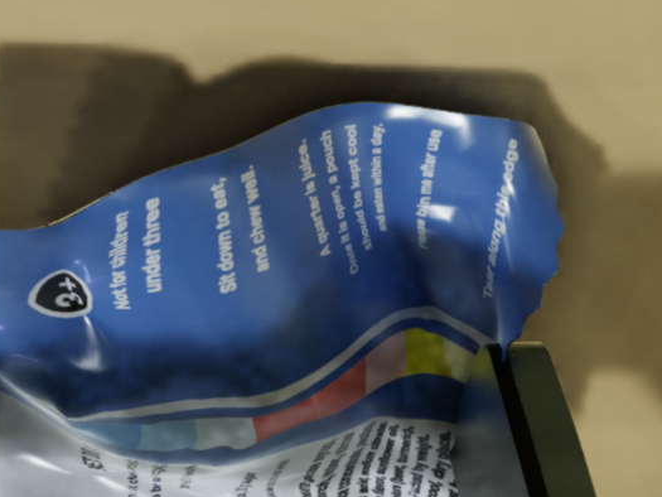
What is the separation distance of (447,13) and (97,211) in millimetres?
42

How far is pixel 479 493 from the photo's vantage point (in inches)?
4.79

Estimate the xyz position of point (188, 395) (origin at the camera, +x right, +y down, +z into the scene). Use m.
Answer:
(-0.015, 0.016, 0.111)

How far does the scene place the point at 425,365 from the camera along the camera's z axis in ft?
0.419

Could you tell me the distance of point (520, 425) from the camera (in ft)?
0.363

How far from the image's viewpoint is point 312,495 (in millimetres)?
138

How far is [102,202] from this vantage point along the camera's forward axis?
95 mm

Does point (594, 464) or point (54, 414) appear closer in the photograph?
point (54, 414)

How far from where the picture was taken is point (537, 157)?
114 mm

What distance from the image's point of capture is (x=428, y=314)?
0.125 meters

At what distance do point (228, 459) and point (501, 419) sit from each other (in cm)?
3.1

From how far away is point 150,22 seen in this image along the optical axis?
0.105 metres

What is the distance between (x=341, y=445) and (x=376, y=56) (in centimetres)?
4.9

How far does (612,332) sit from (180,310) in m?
0.069

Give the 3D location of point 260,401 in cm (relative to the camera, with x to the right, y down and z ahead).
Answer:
(-0.8, 1.7, 11.2)
